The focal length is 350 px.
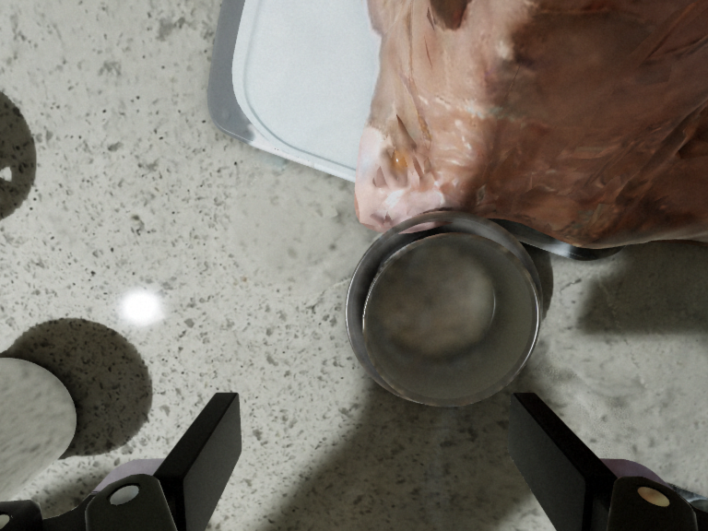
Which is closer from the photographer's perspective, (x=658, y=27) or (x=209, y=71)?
(x=658, y=27)

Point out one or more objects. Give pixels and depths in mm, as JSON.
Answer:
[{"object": "silver bowl", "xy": [442, 316], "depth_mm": 255}, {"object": "white flat board", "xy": [288, 73], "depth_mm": 222}]

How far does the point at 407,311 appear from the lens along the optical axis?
0.833ft

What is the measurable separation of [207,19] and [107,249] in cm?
16.9

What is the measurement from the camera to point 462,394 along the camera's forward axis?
228mm

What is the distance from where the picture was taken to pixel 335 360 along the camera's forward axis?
0.856ft

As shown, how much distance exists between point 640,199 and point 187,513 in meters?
0.260

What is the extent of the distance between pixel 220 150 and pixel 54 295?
15.8 cm

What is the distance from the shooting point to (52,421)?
23.6cm

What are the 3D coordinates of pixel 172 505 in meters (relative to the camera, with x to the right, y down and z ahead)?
(-0.038, 0.050, 0.072)

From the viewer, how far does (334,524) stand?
0.922 feet

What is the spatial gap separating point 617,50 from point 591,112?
2.9 cm

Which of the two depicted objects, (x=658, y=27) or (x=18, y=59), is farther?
(x=18, y=59)

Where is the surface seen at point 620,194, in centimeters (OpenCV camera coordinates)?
(15.4, -4.1, 19.9)

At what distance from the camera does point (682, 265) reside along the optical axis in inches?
10.18

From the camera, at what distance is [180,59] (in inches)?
8.97

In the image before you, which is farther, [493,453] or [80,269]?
[493,453]

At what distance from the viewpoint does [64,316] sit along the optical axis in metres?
0.250
